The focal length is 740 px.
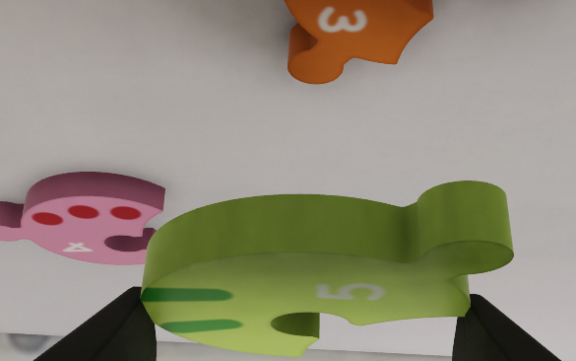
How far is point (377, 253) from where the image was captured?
0.093 m

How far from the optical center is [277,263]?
9.5 cm

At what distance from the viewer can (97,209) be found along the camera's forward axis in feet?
0.692

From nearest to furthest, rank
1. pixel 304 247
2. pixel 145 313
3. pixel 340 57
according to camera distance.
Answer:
1. pixel 304 247
2. pixel 145 313
3. pixel 340 57

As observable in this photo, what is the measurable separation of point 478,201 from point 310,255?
0.021m

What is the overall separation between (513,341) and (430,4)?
0.067 m

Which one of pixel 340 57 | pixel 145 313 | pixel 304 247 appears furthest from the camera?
pixel 340 57

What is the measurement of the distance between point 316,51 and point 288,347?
0.057m

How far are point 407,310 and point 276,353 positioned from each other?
3.2cm

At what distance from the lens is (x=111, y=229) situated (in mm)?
222

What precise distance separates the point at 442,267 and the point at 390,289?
0.033ft

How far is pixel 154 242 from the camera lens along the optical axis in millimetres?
106

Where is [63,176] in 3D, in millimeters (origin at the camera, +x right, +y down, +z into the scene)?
(-62, -1, 208)

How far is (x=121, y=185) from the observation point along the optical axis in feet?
0.678

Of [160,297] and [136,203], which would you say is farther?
[136,203]

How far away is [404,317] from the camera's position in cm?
11.3

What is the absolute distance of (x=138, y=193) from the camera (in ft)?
0.682

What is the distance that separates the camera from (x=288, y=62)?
5.84 inches

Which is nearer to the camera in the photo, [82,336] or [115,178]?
[82,336]

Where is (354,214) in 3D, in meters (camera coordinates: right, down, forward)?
(0.008, 0.004, 0.094)

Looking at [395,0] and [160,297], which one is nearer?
[160,297]

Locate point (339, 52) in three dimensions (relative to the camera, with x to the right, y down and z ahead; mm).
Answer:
(10, -25, 145)
